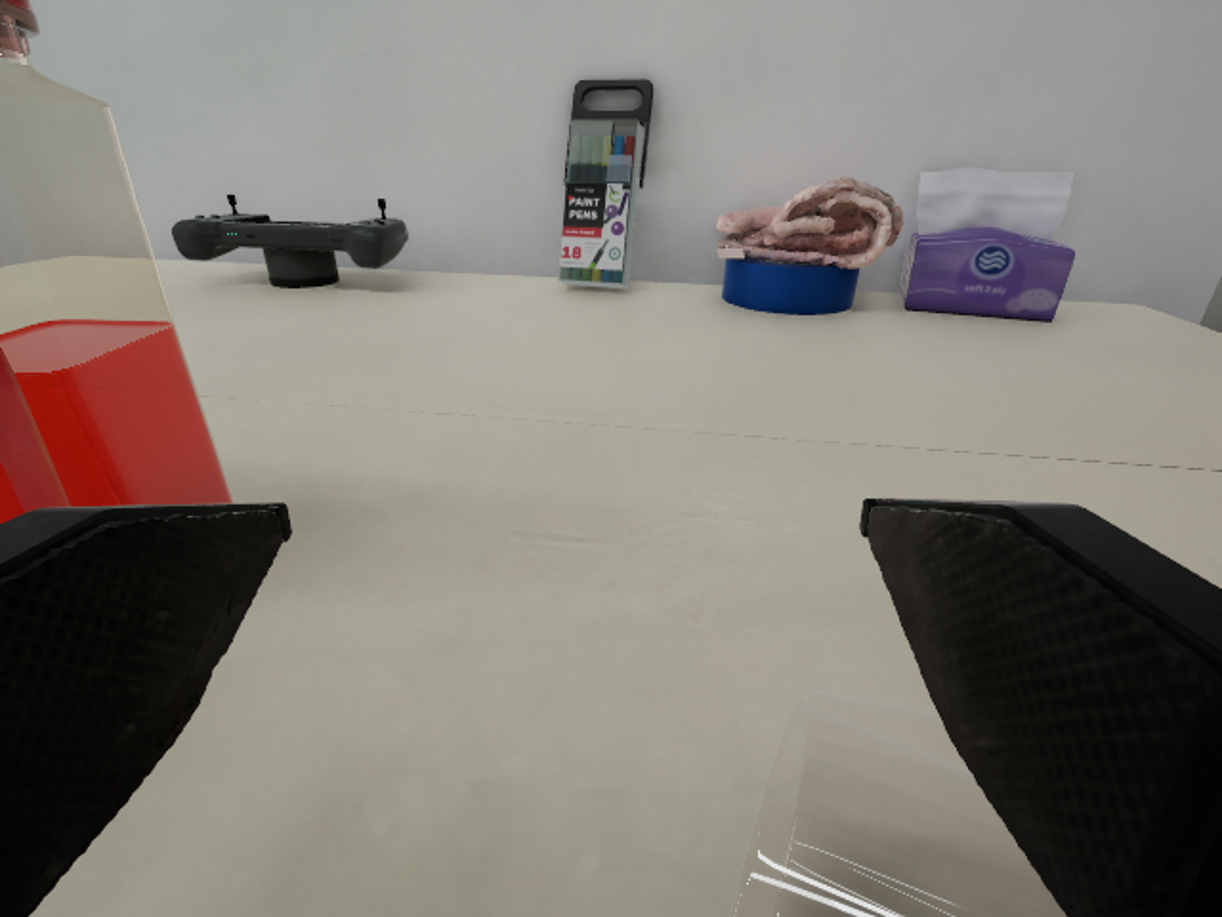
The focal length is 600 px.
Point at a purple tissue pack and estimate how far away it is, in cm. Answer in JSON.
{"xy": [969, 228], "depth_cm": 53.2}
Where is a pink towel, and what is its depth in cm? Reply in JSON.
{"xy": [841, 211], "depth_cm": 51.1}
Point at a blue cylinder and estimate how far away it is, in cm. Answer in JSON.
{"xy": [749, 293], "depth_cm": 53.1}
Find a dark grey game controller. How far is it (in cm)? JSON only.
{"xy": [375, 251], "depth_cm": 54.8}
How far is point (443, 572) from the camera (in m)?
0.197
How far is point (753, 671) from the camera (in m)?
0.161
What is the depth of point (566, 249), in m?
0.587
